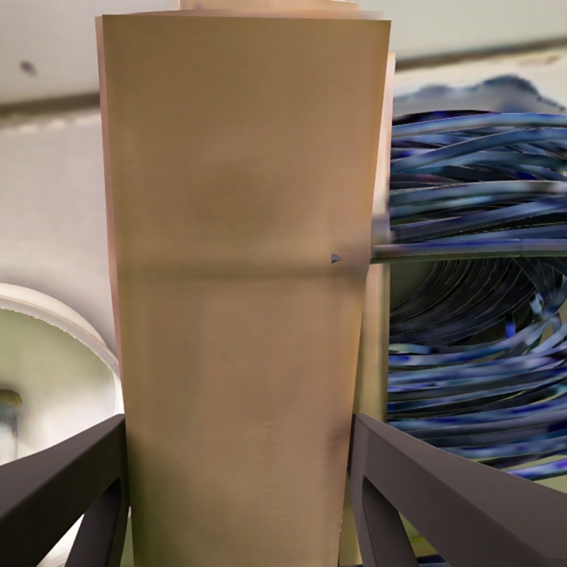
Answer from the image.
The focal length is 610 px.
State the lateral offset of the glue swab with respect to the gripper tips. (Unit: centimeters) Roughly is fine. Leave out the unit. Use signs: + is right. -8
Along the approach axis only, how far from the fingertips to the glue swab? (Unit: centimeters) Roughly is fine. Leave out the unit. 7
